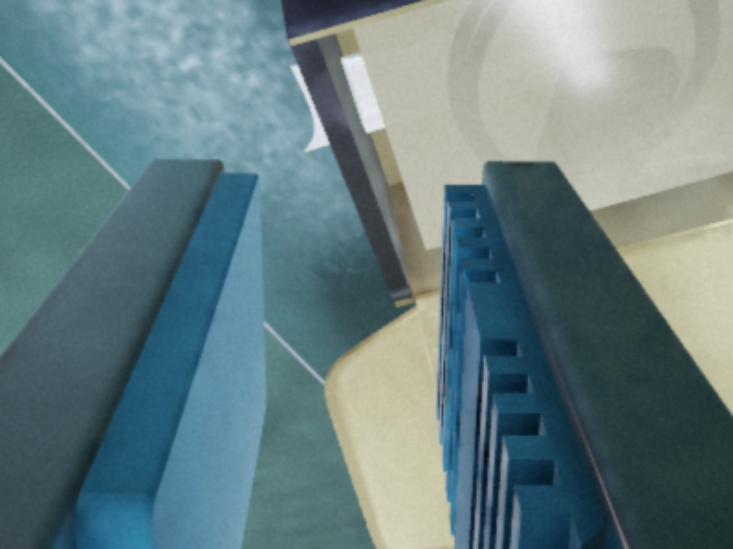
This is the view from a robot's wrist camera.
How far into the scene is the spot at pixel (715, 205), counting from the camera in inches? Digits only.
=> 9.3
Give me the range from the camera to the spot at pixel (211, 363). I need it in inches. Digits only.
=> 2.3
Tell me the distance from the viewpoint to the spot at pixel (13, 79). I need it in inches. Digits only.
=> 47.5
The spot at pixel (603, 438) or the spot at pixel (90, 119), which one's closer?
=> spot at pixel (603, 438)
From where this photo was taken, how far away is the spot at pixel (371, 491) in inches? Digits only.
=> 10.4
